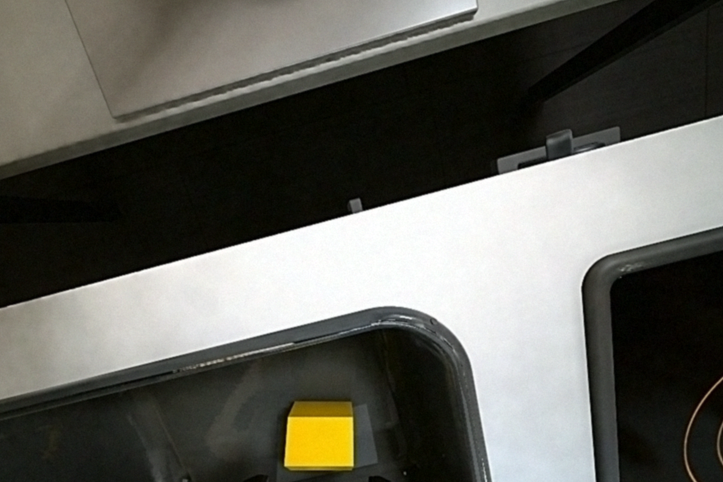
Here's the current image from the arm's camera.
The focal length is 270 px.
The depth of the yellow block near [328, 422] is 16.3 centimetres.
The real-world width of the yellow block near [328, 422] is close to 4.1 centimetres.
